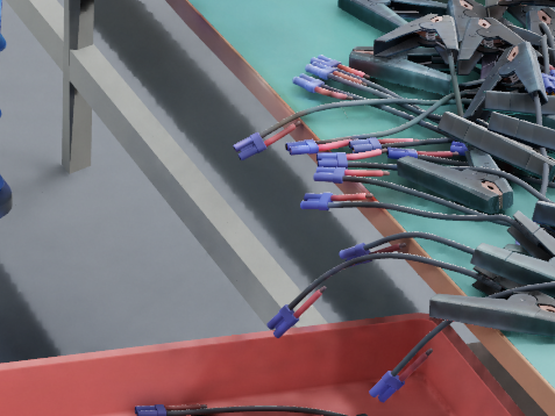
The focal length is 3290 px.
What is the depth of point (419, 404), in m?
3.21
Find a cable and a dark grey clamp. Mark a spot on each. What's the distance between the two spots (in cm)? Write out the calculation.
Cable: at (161, 408), depth ≈ 315.7 cm
Dark grey clamp: at (485, 40), depth ≈ 335.7 cm
Gap in the image plane ≈ 47.1 cm
Depth gap = 335.7 − 315.7 = 20.0 cm
Distance = √(gap in the image plane² + depth gap²) = √(47.1² + 20.0²) = 51.2 cm
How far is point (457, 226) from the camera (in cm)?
305.2
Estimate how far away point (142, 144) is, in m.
4.58
